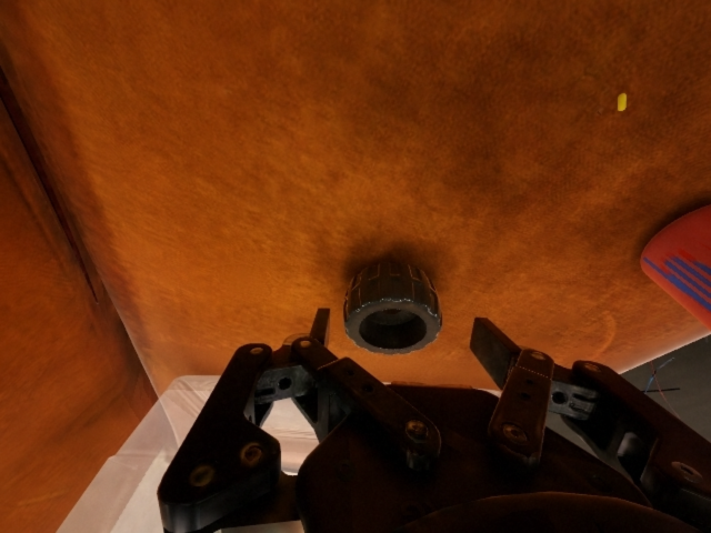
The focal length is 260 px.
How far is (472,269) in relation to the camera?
16.1cm

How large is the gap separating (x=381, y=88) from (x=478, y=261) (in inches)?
4.22

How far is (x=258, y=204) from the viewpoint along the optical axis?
0.141 meters

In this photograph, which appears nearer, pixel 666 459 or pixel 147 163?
pixel 666 459

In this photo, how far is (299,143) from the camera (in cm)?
11.9

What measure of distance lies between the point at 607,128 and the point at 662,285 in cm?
9.2

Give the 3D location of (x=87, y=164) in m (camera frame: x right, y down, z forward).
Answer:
(-0.146, -0.055, 0.142)

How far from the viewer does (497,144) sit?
0.375 feet

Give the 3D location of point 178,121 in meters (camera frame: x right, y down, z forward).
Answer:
(-0.081, -0.066, 0.119)

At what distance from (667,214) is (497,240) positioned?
79mm

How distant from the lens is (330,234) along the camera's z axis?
150 millimetres

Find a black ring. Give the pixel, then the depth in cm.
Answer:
(397,291), 14.0 cm

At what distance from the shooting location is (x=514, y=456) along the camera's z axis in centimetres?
6.3

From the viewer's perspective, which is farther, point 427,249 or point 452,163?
point 427,249

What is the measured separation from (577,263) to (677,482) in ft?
0.392

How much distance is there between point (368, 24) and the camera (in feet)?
0.301

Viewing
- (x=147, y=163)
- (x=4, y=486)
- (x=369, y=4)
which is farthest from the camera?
(x=4, y=486)

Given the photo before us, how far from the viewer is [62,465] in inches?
9.55
